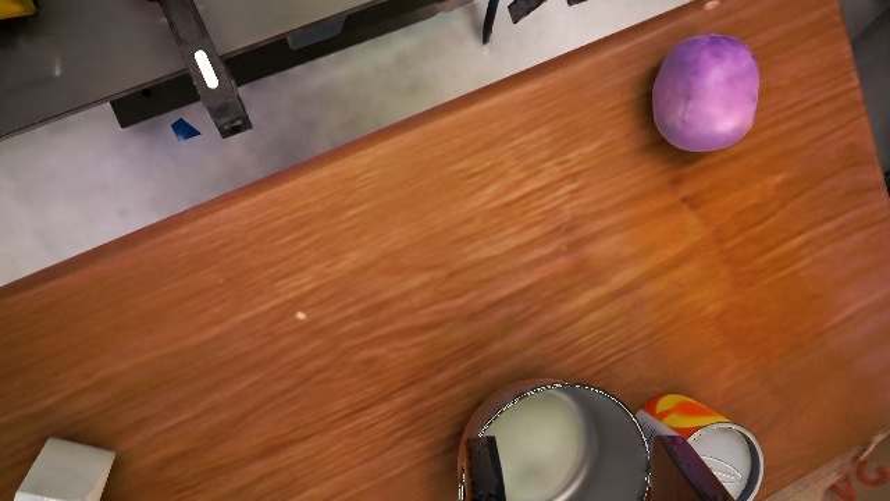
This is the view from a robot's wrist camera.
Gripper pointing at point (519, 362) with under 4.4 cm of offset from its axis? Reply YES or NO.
NO

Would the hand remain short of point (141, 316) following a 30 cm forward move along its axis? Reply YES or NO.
NO

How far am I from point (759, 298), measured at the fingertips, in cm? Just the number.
36.4

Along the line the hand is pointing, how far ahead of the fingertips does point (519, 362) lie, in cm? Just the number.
26.7

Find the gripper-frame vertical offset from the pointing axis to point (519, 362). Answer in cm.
5.8 down

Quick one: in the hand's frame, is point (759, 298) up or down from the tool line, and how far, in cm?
2.6 down

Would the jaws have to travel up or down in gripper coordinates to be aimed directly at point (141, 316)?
down

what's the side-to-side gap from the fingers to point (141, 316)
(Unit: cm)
20.0 left

